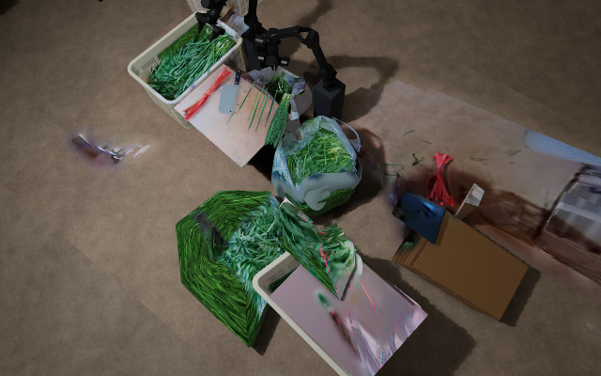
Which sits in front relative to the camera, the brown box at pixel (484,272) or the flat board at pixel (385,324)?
flat board
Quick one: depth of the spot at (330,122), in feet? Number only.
7.7
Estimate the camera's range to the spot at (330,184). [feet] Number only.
7.4
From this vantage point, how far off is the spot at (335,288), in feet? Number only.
6.3
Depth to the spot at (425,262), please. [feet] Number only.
7.4
